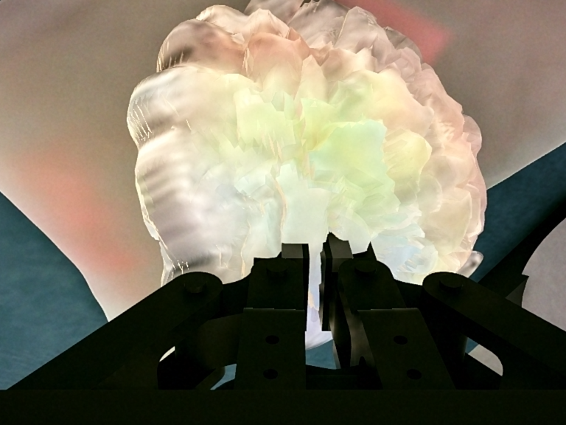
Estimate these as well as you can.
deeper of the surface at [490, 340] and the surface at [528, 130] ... surface at [528, 130]
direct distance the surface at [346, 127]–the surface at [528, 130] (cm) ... 18.8
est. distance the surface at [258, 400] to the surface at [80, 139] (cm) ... 25.4
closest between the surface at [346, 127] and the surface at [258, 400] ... surface at [258, 400]
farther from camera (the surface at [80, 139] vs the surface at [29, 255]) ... surface at [29, 255]
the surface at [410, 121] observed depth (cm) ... 16.5
